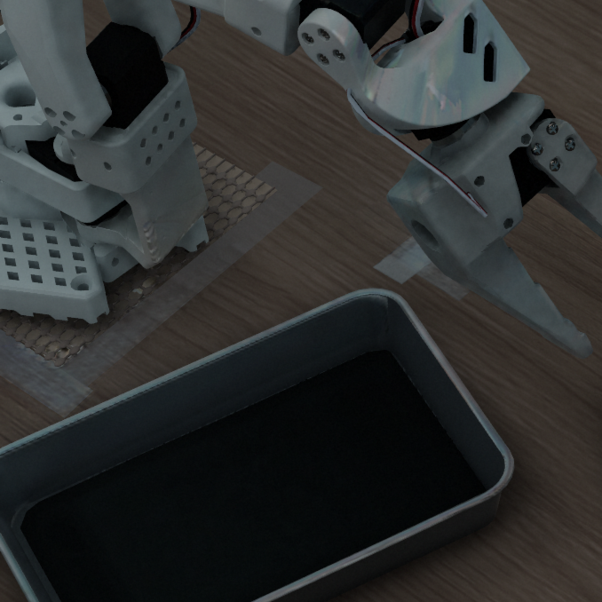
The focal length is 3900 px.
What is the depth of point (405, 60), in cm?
145.6
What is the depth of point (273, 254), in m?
1.679
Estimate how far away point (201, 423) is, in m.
1.608
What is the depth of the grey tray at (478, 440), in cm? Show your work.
Actual size ≈ 19.4 cm
Opposite edges: (22, 590), (463, 384)
Size in pixels = sqrt((463 - 22)^2 + (590 - 384)^2) = 487 px
Depth = focal length * actual size / size in pixels = 3900 * 19.4 / 487 = 155.4 cm
